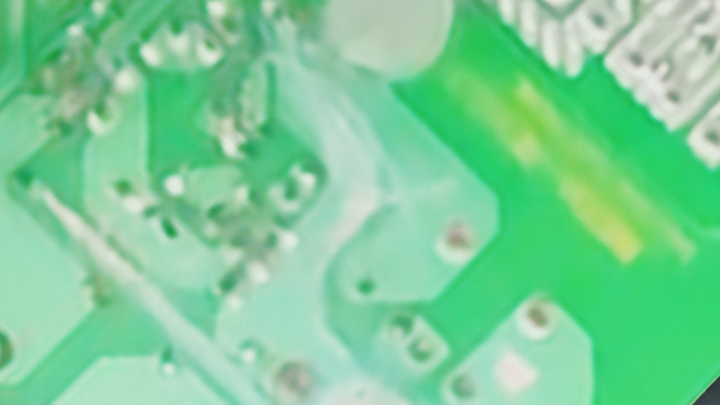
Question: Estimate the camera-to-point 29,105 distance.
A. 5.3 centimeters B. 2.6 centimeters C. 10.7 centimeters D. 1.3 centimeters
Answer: C

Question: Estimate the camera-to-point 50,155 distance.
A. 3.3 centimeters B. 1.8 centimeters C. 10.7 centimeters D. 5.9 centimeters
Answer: C

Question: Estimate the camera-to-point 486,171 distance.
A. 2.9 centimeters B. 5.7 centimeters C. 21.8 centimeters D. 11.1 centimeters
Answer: D

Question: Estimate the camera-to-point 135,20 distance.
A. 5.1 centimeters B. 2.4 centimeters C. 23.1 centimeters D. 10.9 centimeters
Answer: D

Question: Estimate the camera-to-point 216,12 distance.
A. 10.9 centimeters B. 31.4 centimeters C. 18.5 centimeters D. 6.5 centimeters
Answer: A

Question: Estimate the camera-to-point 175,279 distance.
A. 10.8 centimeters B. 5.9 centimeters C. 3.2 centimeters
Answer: A

